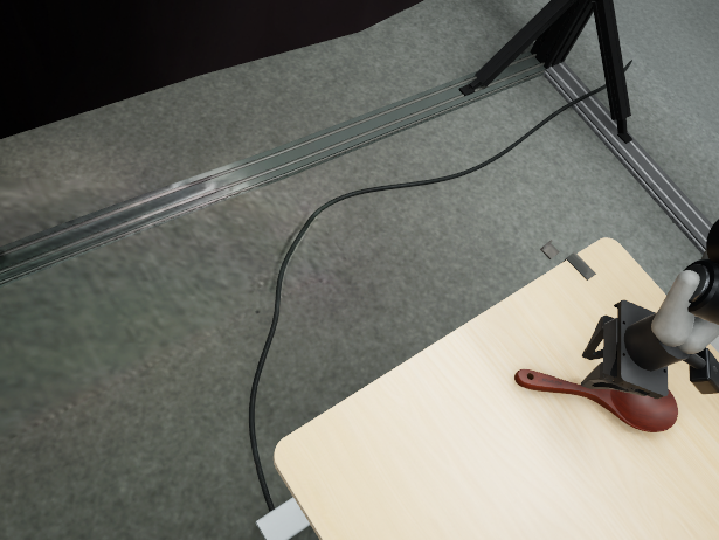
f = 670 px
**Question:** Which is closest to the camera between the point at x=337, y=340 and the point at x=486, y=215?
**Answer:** the point at x=337, y=340

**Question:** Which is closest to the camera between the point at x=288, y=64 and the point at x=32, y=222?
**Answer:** the point at x=32, y=222

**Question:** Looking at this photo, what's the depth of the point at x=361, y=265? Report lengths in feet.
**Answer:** around 5.3 ft

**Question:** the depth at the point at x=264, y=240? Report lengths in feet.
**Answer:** around 5.3 ft

